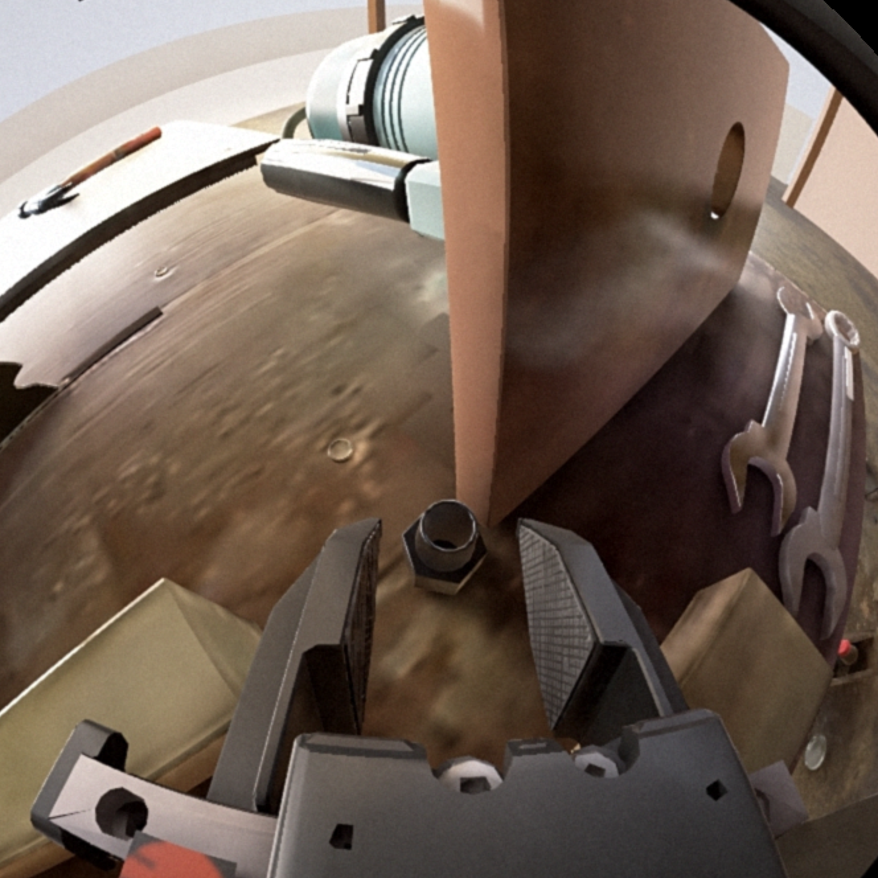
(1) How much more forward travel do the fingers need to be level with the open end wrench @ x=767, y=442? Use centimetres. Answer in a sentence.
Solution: Ignoring sideways offset, the open end wrench @ x=767, y=442 is ahead of the fingertips along the gripper's pointing direction by 5.1 centimetres.
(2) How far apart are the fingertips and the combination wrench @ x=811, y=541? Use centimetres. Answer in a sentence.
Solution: The separation between the fingertips and the combination wrench @ x=811, y=541 measures 16.3 centimetres.
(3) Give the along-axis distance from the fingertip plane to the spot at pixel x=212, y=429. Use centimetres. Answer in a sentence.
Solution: Depth-wise, along the approach, the spot at pixel x=212, y=429 lies in front of the fingers by 5.6 centimetres.
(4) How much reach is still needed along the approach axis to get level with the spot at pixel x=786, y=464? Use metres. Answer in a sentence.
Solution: The fingertips would come level with the spot at pixel x=786, y=464 after a forward move of 0.042 metres.
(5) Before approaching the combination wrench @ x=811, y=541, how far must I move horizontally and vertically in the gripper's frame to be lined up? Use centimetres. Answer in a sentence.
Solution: In the gripper frame, pointing the fingers straight at the combination wrench @ x=811, y=541 calls for a shift of 16.1 centimetres right and 2.8 centimetres down.
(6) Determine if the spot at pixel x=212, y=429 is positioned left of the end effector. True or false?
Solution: true
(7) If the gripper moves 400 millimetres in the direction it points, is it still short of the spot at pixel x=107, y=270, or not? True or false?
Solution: false
